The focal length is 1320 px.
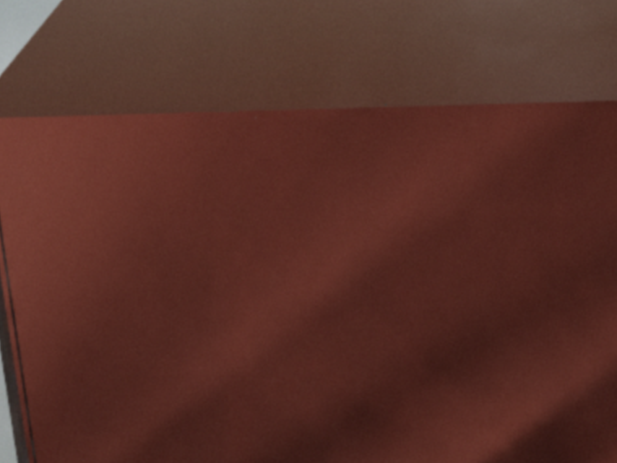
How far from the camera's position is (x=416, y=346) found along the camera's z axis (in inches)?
3.84

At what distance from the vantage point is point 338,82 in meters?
0.096

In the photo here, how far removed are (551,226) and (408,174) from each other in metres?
0.011

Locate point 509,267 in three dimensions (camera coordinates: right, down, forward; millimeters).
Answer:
(14, 3, 95)

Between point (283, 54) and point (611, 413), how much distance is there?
0.037 meters

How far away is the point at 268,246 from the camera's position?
0.094 metres

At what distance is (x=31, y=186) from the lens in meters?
0.093

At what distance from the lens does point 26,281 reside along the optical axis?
0.096 metres

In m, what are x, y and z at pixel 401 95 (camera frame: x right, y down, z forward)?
(0.007, -0.010, 0.092)

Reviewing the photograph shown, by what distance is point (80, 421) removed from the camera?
101 millimetres

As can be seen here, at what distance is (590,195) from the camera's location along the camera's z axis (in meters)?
0.092

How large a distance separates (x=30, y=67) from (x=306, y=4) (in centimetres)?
2.7

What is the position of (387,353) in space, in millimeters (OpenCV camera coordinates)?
(6, 9, 98)

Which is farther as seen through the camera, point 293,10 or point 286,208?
point 293,10

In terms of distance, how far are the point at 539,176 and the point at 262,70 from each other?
0.88 inches

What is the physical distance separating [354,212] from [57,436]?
29 millimetres

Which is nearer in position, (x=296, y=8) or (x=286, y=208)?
(x=286, y=208)

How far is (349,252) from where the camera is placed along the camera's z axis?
0.094m

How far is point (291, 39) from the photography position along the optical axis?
106 millimetres

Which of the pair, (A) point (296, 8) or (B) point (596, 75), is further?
(A) point (296, 8)
